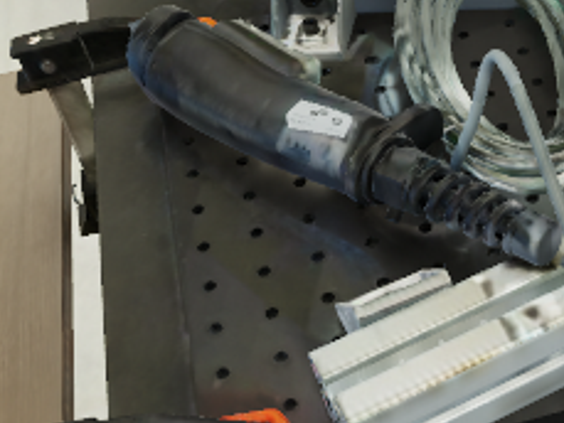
Question: Which one is more in the foreground, pixel (38, 94) or pixel (230, 50)?
Answer: pixel (230, 50)

Question: Which one is more in the foreground, pixel (360, 6) or pixel (129, 392)?
Answer: pixel (129, 392)

Question: Which one is more in the foreground, pixel (18, 15) or pixel (245, 269)?
Answer: pixel (245, 269)

Question: how far away is pixel (296, 237) from the camera in this shot
Use cm.
Answer: 58.0

Question: Next, the distance between pixel (18, 15) and pixel (360, 6). Use cm.
Answer: 164.3

Question: How far is pixel (230, 50) located from pixel (245, 269)? Use cm.
Answer: 10.7

